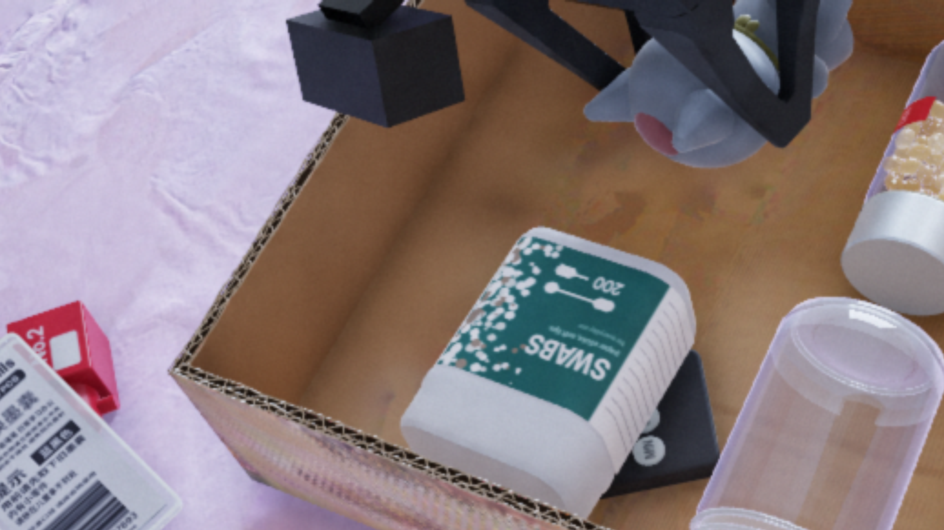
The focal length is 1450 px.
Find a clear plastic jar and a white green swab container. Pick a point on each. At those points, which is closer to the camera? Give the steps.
Clear plastic jar: at (822, 392), depth ≈ 41.0 cm
White green swab container: at (542, 303), depth ≈ 45.2 cm
Depths: 41.0 < 45.2
Closer: clear plastic jar
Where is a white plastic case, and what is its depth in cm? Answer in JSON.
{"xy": [71, 476], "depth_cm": 49.9}
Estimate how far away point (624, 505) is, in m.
0.46
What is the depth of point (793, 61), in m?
0.42
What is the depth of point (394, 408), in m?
0.50
